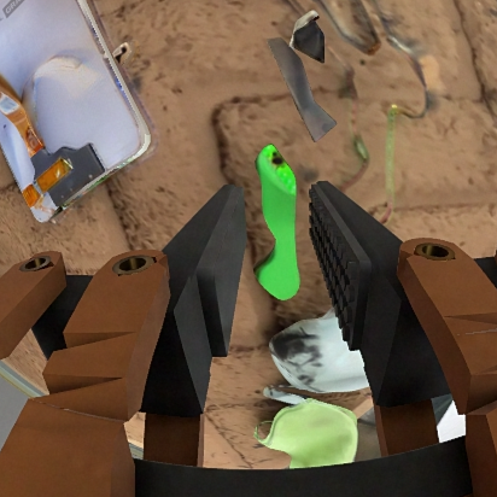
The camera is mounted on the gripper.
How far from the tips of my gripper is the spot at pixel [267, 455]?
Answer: Approximately 197 mm
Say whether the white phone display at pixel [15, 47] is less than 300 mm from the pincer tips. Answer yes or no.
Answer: Yes
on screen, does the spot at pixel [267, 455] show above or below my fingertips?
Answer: Below
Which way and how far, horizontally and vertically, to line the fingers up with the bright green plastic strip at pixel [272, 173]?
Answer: 2 mm to the left, 12 mm up
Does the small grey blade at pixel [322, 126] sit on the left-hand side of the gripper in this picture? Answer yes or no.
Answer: No
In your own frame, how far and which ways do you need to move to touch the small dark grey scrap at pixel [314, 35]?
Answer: 14 mm to the right, 67 mm up, 14 mm forward
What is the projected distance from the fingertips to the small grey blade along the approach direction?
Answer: Approximately 15 mm
